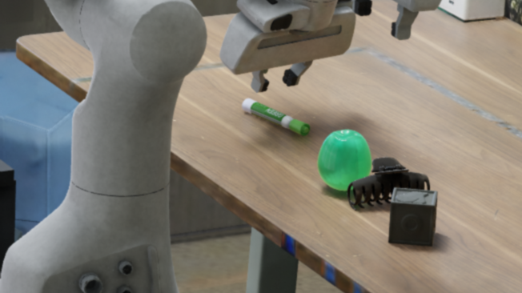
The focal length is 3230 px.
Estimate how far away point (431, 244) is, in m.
3.895
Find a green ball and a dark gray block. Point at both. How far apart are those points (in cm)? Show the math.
Green ball: pixel (338, 160), depth ~ 403.0 cm
Dark gray block: pixel (411, 202), depth ~ 389.0 cm
Offset in the image plane ~ 10.3 cm
Depth offset = 403.0 - 389.0 = 14.0 cm
Distance = sqrt(offset in the image plane**2 + depth offset**2) = sqrt(10.3**2 + 14.0**2) = 17.4 cm
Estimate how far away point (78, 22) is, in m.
3.533
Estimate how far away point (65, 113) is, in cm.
547.8
